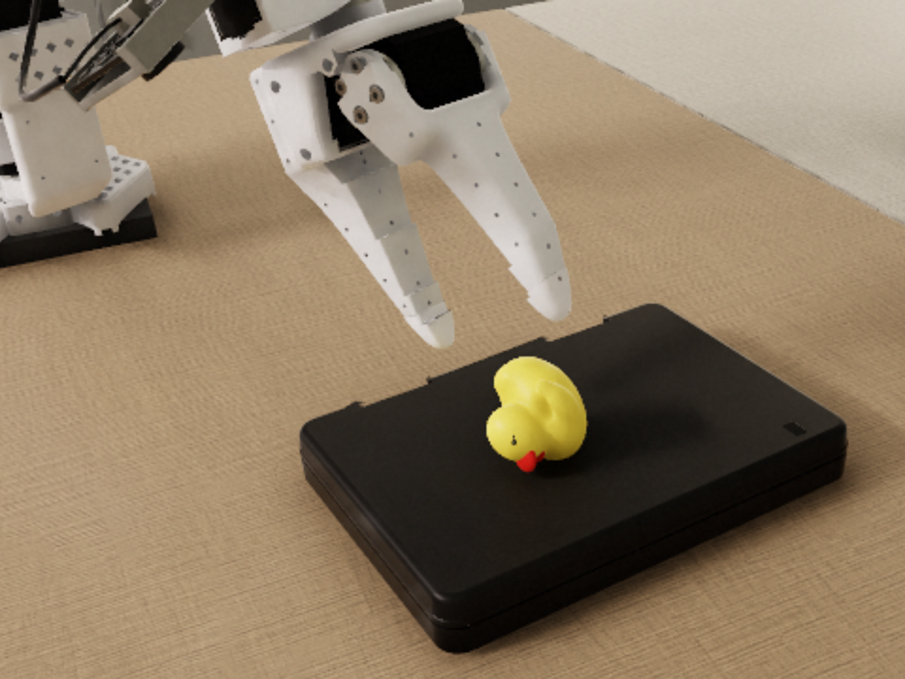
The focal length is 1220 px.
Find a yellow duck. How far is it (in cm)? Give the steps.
Pixel: (540, 421)
Edges: (513, 360), (550, 460)
Span in pixels = √((550 - 513)² + (460 - 360)²) = 107 px
Physical span ≈ 3.3 cm
Depth = focal length · physical span / span in pixels = 1220 · 3.3 / 107 = 37.6 cm
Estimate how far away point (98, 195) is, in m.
0.580
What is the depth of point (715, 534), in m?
0.376
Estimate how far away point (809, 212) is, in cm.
58.8
